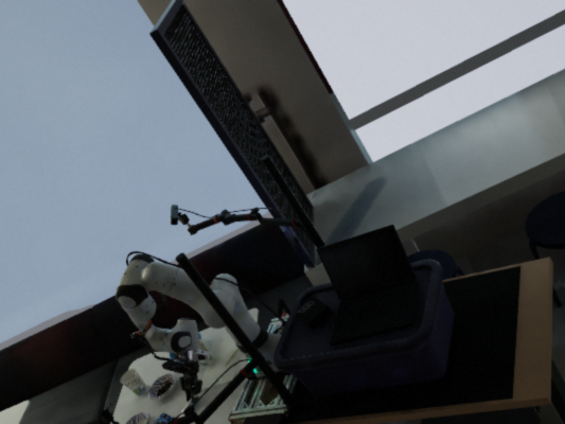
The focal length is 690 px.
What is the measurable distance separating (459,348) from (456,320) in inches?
5.30

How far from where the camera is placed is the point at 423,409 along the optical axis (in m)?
2.158

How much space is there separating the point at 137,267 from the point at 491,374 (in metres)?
1.312

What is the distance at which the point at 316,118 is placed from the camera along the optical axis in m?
3.596

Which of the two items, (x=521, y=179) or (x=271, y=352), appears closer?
(x=271, y=352)

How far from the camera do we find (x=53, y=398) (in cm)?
421.4

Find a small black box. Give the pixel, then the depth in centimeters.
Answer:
[316,316], 242.5 centimeters

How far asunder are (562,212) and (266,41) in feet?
5.350

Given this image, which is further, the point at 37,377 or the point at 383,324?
the point at 37,377

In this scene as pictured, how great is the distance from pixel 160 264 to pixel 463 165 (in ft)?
4.962

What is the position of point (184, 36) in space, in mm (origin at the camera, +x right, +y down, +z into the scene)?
(-419, -754, 2968)

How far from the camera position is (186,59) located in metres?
2.830

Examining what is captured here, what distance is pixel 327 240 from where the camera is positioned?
331.6 cm

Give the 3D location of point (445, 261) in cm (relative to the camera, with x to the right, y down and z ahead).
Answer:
(79.5, 24.0, 332.4)

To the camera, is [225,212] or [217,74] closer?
[225,212]

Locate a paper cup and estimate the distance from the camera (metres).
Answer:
(128, 377), 3.251 metres

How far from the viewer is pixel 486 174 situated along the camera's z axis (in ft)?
9.987

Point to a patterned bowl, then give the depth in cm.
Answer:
(152, 390), 316.8 cm

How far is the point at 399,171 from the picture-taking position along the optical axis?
3.482 metres

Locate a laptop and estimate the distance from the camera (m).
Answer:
(385, 307), 2.287 m

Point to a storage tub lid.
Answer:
(307, 347)

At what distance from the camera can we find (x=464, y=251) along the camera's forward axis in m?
4.004
